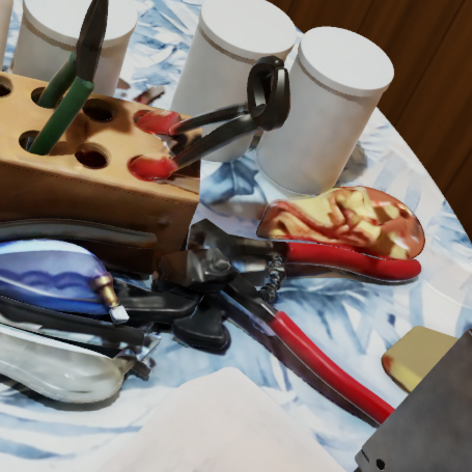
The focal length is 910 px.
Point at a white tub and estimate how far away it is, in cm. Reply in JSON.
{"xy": [343, 85], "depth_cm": 64.0}
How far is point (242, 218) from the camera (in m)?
0.675
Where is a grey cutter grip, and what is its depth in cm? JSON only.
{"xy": [49, 363], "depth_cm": 52.1}
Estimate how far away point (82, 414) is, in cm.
52.0
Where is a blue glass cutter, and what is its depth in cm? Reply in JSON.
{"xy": [38, 272], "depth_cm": 54.7}
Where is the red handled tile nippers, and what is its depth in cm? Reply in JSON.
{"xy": [200, 265], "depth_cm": 57.9}
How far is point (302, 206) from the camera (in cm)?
69.5
